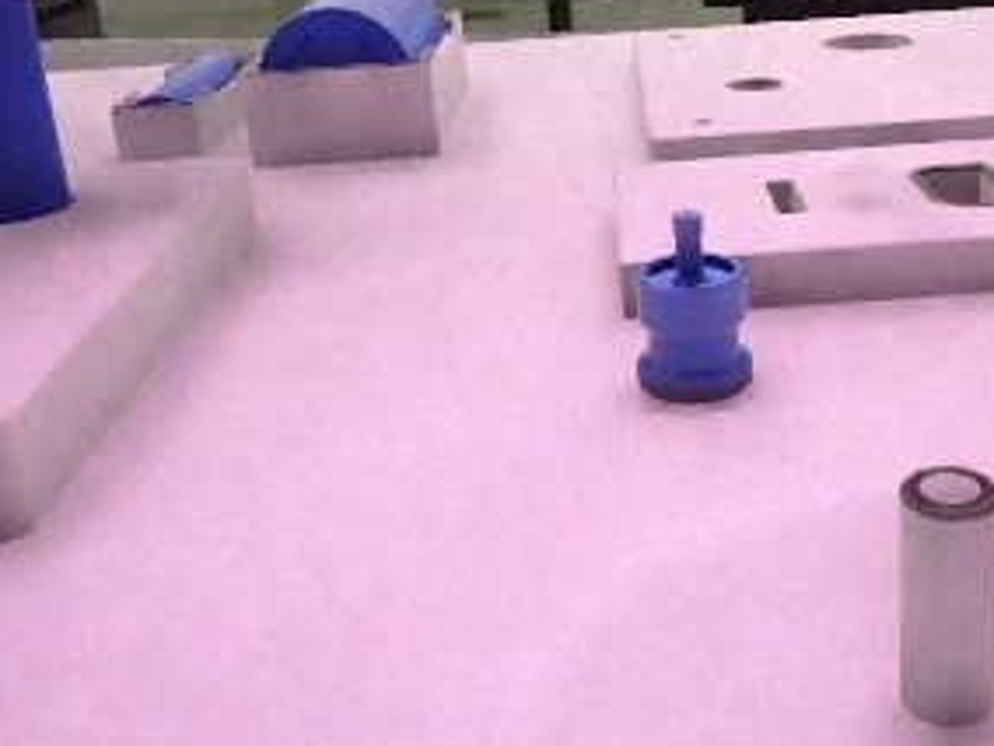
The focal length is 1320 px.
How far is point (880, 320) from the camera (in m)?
0.181
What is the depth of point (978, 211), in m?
0.196
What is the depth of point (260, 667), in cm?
11.7
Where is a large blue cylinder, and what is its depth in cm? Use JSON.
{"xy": [355, 19], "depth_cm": 27.0}
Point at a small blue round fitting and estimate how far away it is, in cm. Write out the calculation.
Pixel: (684, 362)
Opposite edges: (694, 210), (694, 405)
Size in the image = 405 - 210 = 195 px
Actual size ≈ 2.4 cm
Depth = focal length * actual size / size in the image = 1320 * 2.4 / 195 = 16.2 cm
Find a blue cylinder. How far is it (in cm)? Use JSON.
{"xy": [26, 169], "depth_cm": 20.4}
